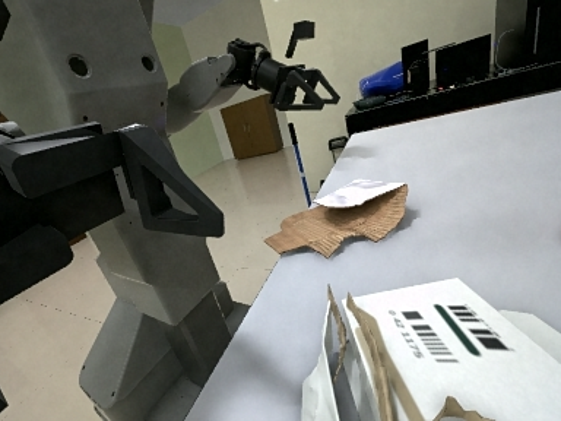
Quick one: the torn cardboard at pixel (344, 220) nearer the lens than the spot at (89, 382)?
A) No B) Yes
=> B)
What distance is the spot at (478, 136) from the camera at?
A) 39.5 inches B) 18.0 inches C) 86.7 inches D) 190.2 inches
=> B)
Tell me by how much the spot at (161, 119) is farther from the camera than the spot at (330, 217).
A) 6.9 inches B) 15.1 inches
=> A)
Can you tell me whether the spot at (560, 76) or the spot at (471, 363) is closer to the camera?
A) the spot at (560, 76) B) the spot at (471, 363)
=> B)
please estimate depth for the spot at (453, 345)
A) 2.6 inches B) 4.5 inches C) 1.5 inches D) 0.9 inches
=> B)
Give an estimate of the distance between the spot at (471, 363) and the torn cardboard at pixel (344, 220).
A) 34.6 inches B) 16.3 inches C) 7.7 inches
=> C)
